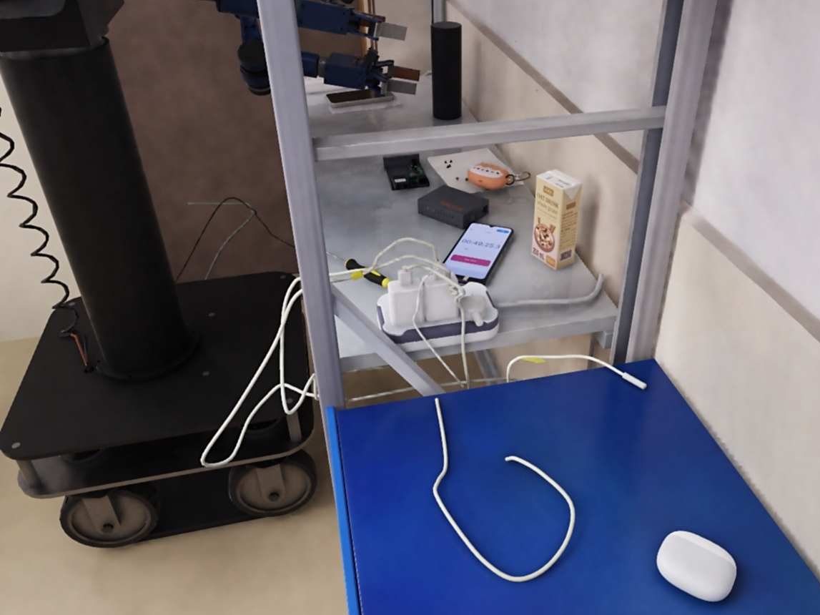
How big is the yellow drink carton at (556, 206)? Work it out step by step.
Physical span: about 14.1 cm
Edges: (553, 268), (559, 171)
Span in the image = sqrt((559 - 553)^2 + (268 - 171)^2) = 97 px
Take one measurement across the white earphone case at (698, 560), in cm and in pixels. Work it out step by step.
Physical span: about 5.1 cm
Edges: (684, 591), (709, 540)
Span in the image = sqrt((709 - 684)^2 + (591 - 540)^2) = 57 px
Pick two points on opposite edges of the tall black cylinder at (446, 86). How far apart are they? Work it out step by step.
Physical span: about 15.5 cm
Edges: (446, 47), (446, 120)
Span in the image = 120 - 47 = 73 px
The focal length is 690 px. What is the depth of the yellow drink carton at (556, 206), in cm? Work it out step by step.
Depth = focal length * physical span / span in the image = 690 * 14.1 / 97 = 100.3 cm
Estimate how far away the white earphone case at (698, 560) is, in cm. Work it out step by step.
Depth = focal length * physical span / span in the image = 690 * 5.1 / 57 = 61.7 cm
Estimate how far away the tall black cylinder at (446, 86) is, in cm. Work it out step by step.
Depth = focal length * physical span / span in the image = 690 * 15.5 / 73 = 146.5 cm
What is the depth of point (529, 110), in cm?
121.8
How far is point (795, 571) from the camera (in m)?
0.609
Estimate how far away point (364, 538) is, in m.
0.639
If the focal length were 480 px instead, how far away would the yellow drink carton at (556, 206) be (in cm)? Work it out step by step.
Depth = focal length * physical span / span in the image = 480 * 14.1 / 97 = 69.8 cm
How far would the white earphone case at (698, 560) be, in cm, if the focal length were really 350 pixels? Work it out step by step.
Depth = focal length * physical span / span in the image = 350 * 5.1 / 57 = 31.3 cm
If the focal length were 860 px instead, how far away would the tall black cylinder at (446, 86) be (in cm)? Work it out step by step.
Depth = focal length * physical span / span in the image = 860 * 15.5 / 73 = 182.6 cm
